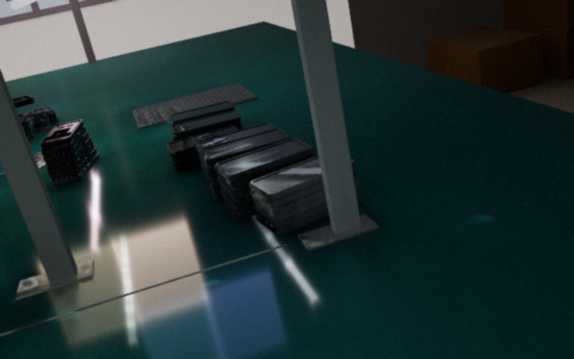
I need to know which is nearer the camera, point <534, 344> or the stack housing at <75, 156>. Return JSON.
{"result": "point <534, 344>"}
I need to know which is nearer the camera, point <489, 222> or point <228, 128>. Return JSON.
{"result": "point <489, 222>"}
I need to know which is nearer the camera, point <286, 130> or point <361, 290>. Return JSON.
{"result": "point <361, 290>"}
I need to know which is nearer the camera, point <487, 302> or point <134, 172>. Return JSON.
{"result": "point <487, 302>"}
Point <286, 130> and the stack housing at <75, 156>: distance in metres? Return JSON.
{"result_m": 0.41}
